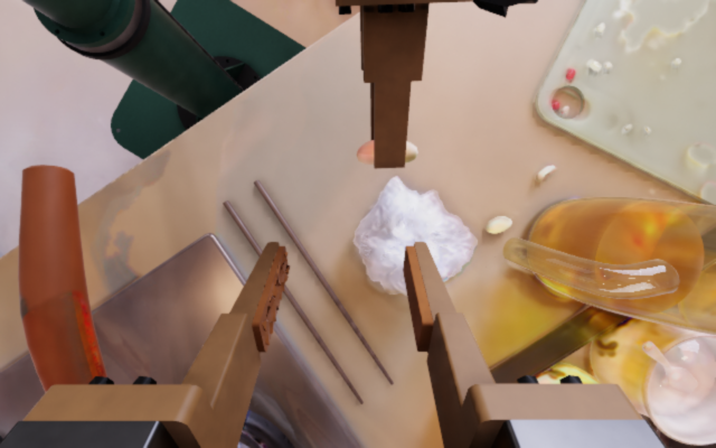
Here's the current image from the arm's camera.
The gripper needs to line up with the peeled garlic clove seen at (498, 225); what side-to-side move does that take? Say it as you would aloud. Right: one hundred thirty-six millimetres
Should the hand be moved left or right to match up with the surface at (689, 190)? Right
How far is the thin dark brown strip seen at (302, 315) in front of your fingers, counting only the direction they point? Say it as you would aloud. One hundred twenty millimetres
